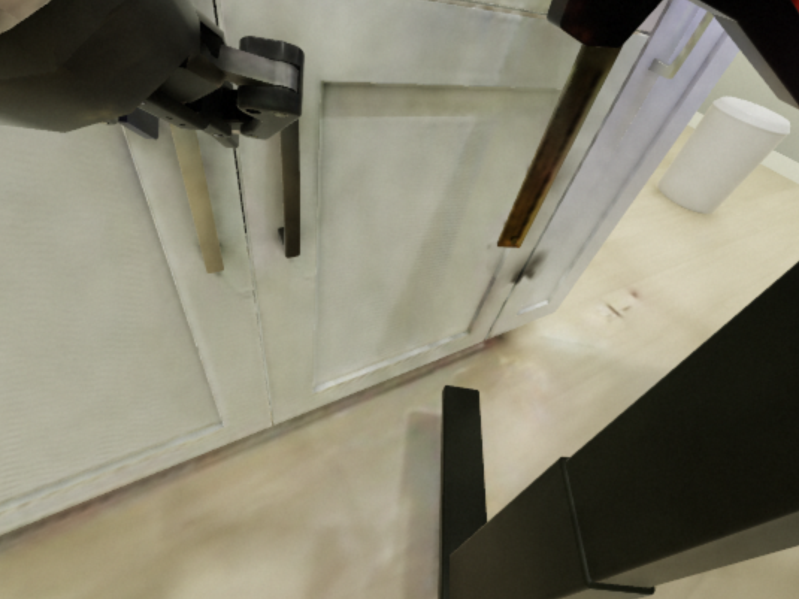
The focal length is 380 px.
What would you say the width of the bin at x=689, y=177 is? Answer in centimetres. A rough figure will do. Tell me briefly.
The bin at x=689, y=177 has a width of 29 centimeters.

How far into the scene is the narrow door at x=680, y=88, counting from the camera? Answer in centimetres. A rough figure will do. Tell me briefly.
The estimated depth of the narrow door at x=680, y=88 from the camera is 53 centimeters.

